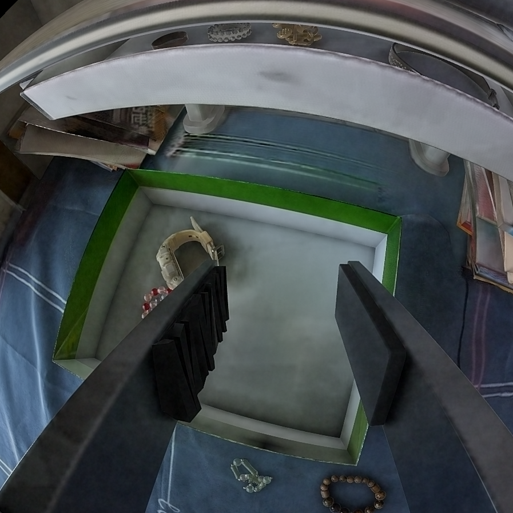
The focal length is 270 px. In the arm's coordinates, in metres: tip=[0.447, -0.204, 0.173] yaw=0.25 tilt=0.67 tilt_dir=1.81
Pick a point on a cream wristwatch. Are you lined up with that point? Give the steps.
Cream wristwatch: at (169, 260)
Where the gripper would land if lowered straight down: (282, 338)
Gap right in the image ~ -0.105 m
Gap up in the image ~ 0.063 m
Image right, in the arm's axes = (cos(yaw), sin(yaw)) = (cos(0.25), sin(0.25)) = (0.969, 0.247)
Image up, in the arm's axes = (-sin(yaw), cos(yaw)) = (-0.247, 0.969)
Move = gap right * image right + gap up * image up = -0.105 * (0.969, 0.247) + 0.063 * (-0.247, 0.969) = (-0.117, 0.035) m
Goal = tip + move = (0.447, -0.204) + (-0.117, 0.035) = (0.330, -0.169) m
Distance to move = sqrt((-0.117)**2 + 0.035**2) = 0.122 m
Lined up (within 0.02 m)? 0.122 >= 0.02, so no
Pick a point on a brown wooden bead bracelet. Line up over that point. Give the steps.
Brown wooden bead bracelet: at (378, 493)
Where the gripper would land if lowered straight down: (282, 338)
Gap right in the image ~ 0.097 m
Gap up in the image ~ -0.164 m
Image right, in the arm's axes = (cos(yaw), sin(yaw)) = (cos(0.25), sin(0.25)) = (0.969, 0.247)
Image up, in the arm's axes = (-sin(yaw), cos(yaw)) = (-0.247, 0.969)
Move = gap right * image right + gap up * image up = 0.097 * (0.969, 0.247) + (-0.164) * (-0.247, 0.969) = (0.135, -0.135) m
Goal = tip + move = (0.447, -0.204) + (0.135, -0.135) = (0.582, -0.339) m
Distance to move = sqrt(0.135**2 + (-0.135)**2) = 0.191 m
Lined up already (within 0.02 m)? 0.191 >= 0.02, so no
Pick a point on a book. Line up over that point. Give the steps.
Book: at (482, 253)
Where the gripper would land if lowered straight down: (282, 338)
Gap right in the image ~ 0.201 m
Gap up in the image ~ 0.073 m
Image right, in the arm's axes = (cos(yaw), sin(yaw)) = (cos(0.25), sin(0.25)) = (0.969, 0.247)
Image up, in the arm's axes = (-sin(yaw), cos(yaw)) = (-0.247, 0.969)
Move = gap right * image right + gap up * image up = 0.201 * (0.969, 0.247) + 0.073 * (-0.247, 0.969) = (0.177, 0.120) m
Goal = tip + move = (0.447, -0.204) + (0.177, 0.120) = (0.624, -0.084) m
Distance to move = sqrt(0.177**2 + 0.120**2) = 0.214 m
Lined up already (within 0.02 m)? 0.214 >= 0.02, so no
